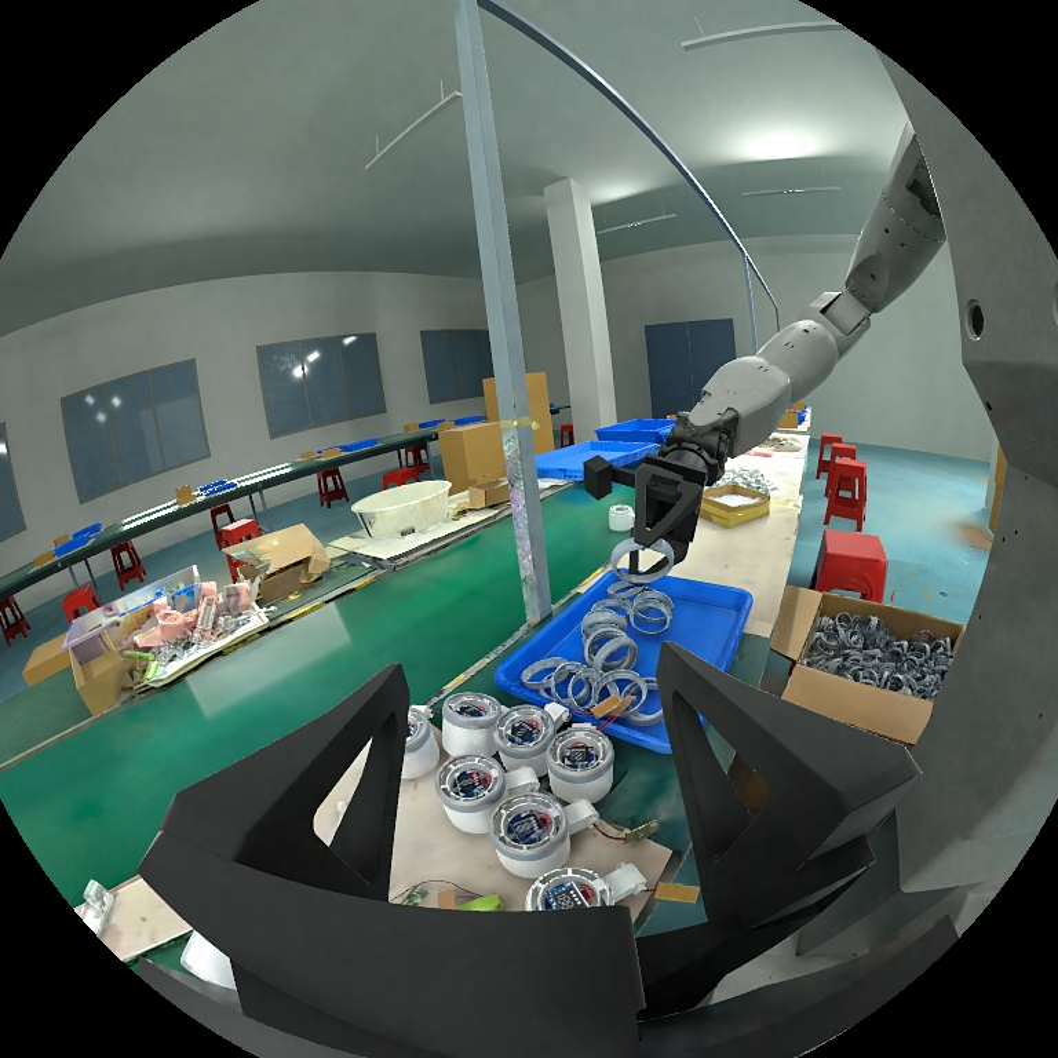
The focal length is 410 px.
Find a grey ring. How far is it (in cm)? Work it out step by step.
Pixel: (630, 543)
Endpoints: (610, 559), (673, 562)
Span in pixels = √((673 − 610)² + (562 − 559)²) = 63 px
Real span ≈ 5.9 cm
Depth = focal length × real span ÷ span in pixels = 410 × 5.9 ÷ 63 = 38.4 cm
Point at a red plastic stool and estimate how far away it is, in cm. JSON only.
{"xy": [863, 572], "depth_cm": 103.5}
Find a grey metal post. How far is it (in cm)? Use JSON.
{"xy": [524, 481], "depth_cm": 53.0}
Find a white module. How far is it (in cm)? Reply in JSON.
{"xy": [571, 886], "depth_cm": 19.5}
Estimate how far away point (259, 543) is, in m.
0.773
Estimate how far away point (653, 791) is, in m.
0.310
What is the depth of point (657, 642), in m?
0.521
